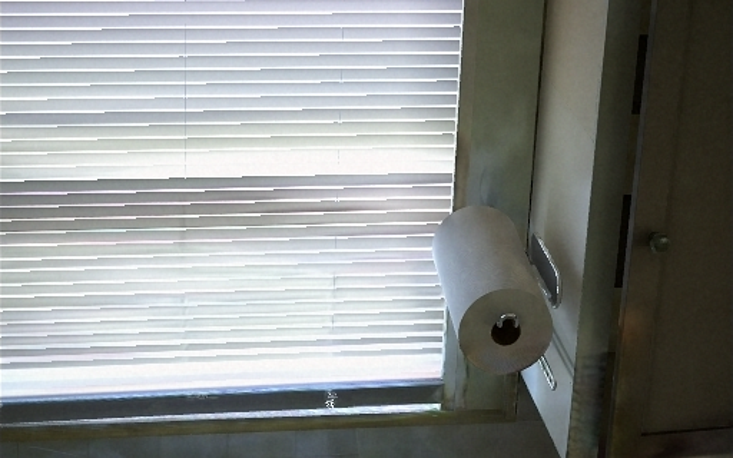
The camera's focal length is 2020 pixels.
Query: Depth of the paper towel holder at (549, 285) from the viewer? Use feet. Tell me briefly.
Result: Approximately 9.5 ft.
Query: How far back from the lens is the paper towel roll at (467, 241)? Use feet. Tell me briefly.
Result: Roughly 9.6 ft from the viewpoint.
Query: how far away is the surface at (709, 377) from the camera in this shot
Use feet. Tell me briefly.
Result: Roughly 9.5 ft from the viewpoint.
Query: How far away does the surface at (398, 43) sit from the point where this was shot? Use feet. Tell me briefly.
Result: 9.8 ft, roughly.
